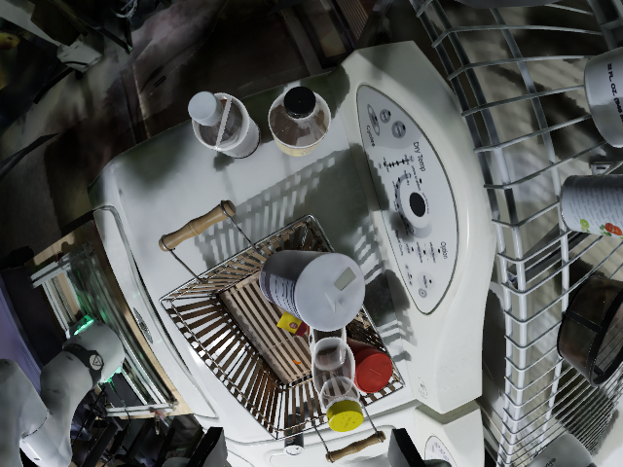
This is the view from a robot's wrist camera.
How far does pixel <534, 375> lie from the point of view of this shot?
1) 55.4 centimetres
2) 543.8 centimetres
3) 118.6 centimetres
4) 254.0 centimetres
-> 1
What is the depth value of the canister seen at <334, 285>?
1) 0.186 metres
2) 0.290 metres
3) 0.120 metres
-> 2
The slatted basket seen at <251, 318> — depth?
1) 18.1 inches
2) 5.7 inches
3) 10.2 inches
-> 1
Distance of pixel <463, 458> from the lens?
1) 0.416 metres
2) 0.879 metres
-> 1
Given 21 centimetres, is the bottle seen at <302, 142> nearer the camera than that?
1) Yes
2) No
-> 2
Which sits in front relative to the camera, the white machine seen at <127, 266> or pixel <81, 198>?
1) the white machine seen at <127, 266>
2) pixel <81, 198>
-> 1
